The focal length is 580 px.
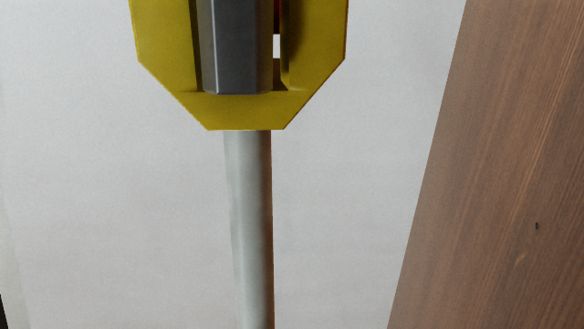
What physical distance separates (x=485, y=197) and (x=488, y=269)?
4.6 cm

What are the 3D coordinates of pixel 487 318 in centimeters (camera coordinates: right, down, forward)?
(12.7, 10.0, 38.0)

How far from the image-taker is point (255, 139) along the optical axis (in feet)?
0.153

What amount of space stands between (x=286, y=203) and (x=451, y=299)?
0.157 meters

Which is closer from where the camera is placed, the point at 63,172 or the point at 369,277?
the point at 63,172

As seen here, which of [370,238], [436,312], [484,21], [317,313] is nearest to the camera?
[484,21]

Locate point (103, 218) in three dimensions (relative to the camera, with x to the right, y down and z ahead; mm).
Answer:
(-160, 46, 496)

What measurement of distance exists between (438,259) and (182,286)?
236mm

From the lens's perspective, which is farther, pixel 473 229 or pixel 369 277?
pixel 369 277

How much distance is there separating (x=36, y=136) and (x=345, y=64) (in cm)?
24.4

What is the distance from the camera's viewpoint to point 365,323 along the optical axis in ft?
1.950

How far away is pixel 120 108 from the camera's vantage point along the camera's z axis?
0.445 meters

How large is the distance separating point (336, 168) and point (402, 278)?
13.7cm

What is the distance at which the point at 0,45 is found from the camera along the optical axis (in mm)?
411

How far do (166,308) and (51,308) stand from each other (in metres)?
0.105

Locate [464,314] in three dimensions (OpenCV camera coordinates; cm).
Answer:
(12.2, 10.7, 41.6)

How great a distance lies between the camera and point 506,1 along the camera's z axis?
36.5 cm

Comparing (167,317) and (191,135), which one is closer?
(191,135)

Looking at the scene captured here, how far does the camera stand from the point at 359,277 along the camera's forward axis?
0.560 meters

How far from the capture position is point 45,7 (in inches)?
15.79

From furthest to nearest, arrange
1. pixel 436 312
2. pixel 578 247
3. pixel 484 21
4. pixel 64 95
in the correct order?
pixel 436 312, pixel 64 95, pixel 484 21, pixel 578 247

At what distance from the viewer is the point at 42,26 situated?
407 millimetres

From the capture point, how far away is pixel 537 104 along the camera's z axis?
32.8 centimetres
